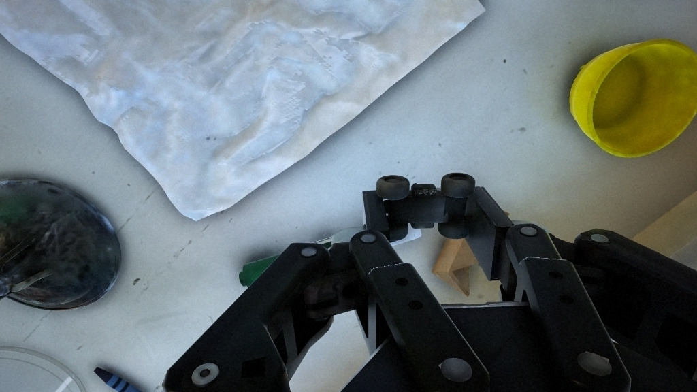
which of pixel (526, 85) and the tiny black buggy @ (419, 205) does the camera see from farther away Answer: pixel (526, 85)
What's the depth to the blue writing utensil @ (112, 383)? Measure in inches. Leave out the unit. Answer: 11.9
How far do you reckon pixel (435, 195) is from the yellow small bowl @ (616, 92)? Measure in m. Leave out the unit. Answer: 0.163
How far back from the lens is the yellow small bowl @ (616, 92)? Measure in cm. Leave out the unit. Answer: 24.5
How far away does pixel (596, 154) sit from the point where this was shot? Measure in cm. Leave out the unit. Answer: 26.3
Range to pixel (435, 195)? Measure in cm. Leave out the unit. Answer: 16.1
